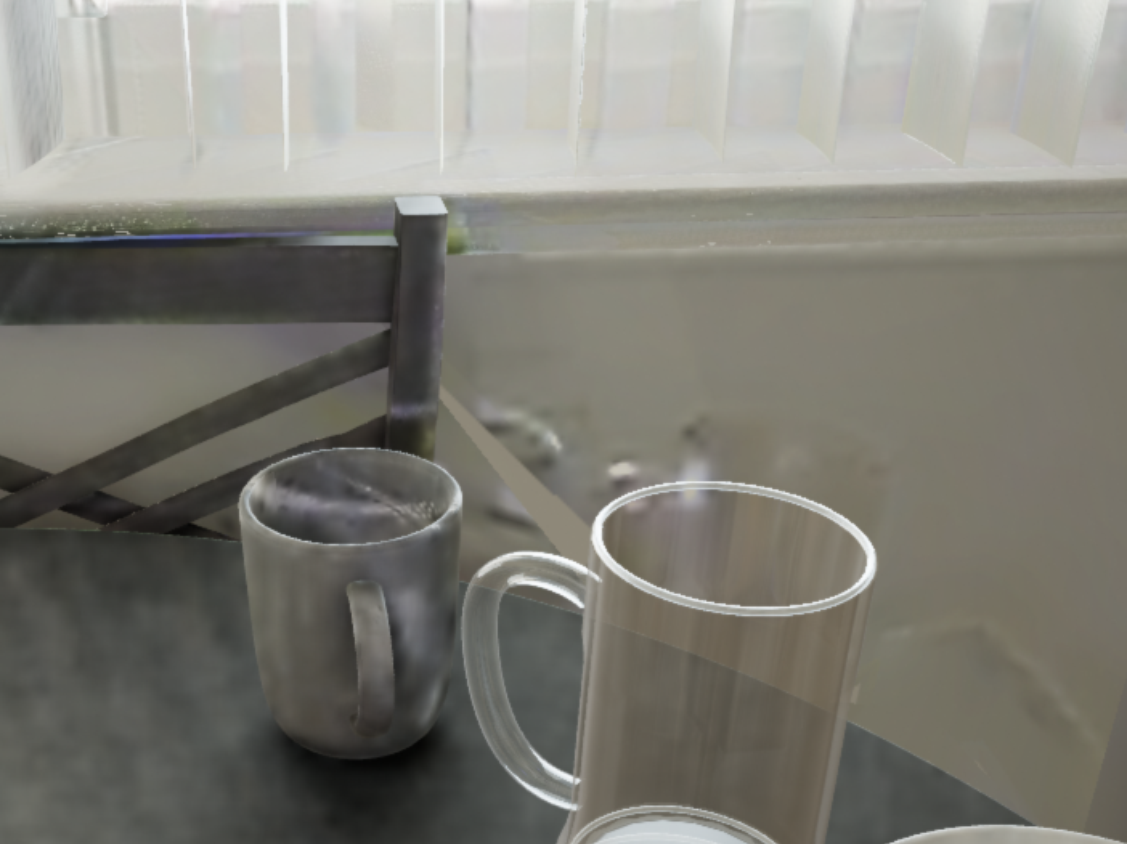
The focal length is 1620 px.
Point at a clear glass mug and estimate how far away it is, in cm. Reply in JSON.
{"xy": [724, 583], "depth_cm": 55.7}
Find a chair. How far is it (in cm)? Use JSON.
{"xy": [284, 279], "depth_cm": 90.0}
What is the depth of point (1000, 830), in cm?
49.9
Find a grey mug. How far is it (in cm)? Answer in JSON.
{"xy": [379, 515], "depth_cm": 68.9}
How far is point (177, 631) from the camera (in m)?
0.757
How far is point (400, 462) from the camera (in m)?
0.673
